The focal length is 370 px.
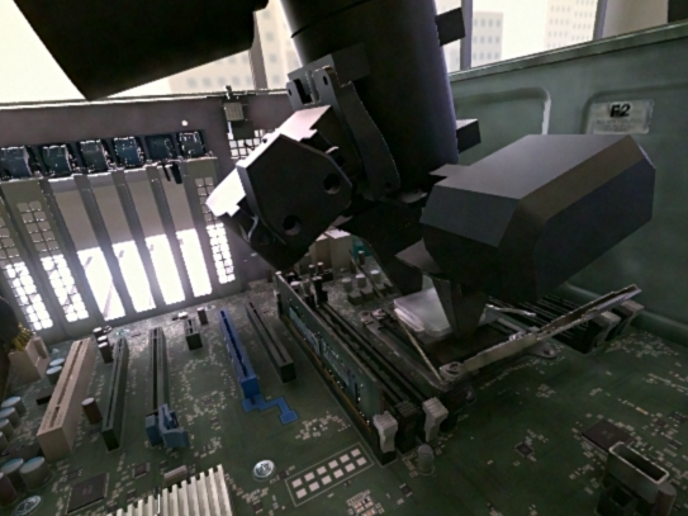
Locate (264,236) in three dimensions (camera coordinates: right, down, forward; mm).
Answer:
(-27, -7, 128)

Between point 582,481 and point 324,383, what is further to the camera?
point 324,383

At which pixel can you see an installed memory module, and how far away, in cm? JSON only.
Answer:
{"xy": [360, 397], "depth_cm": 15.0}

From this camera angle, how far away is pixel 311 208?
11.5 cm

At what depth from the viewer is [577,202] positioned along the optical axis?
91 mm

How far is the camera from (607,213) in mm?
98

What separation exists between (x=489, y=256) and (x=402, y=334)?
0.128m

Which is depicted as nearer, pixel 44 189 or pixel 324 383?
pixel 324 383

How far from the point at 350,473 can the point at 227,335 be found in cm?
11.8

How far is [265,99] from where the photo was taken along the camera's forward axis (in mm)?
293

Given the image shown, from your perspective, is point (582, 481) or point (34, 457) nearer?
point (582, 481)

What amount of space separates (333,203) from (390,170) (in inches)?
1.33

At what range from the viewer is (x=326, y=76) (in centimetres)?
12.7

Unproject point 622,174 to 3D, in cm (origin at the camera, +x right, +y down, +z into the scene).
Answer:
(7.5, -2.2, 9.6)

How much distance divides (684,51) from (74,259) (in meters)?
0.353

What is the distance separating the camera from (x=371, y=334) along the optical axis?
0.738ft

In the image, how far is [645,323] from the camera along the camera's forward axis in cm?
19.6

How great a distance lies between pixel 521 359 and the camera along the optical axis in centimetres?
18.6
